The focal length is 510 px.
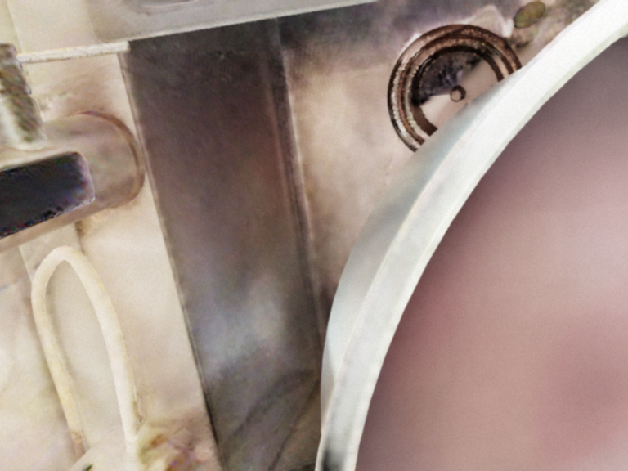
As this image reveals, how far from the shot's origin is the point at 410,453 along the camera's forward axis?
0.140 meters

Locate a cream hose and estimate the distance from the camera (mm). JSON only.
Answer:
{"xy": [101, 294], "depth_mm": 277}

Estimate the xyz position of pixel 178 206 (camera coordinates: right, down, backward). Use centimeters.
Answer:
(-8.9, -1.9, -34.7)

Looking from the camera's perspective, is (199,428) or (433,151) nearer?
(433,151)

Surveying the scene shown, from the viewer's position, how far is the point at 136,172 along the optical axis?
1.038ft

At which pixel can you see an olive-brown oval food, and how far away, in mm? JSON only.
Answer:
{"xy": [536, 8], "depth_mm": 391}

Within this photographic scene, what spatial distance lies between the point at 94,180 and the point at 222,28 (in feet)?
0.596

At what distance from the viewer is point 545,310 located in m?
0.142

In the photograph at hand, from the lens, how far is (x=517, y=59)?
0.413 meters

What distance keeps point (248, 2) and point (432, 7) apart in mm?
218

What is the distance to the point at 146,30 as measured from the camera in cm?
28.7

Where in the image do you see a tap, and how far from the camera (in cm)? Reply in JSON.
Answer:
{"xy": [15, 153], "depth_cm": 24.8}

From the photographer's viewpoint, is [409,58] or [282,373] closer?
[409,58]

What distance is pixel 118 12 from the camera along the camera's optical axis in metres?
0.289

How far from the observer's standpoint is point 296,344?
52.3 cm

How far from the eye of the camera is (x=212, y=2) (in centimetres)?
26.9

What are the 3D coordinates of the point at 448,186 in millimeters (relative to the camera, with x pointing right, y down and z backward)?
(21, -8, -78)

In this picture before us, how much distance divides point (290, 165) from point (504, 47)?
0.728ft

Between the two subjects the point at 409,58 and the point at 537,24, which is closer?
the point at 537,24
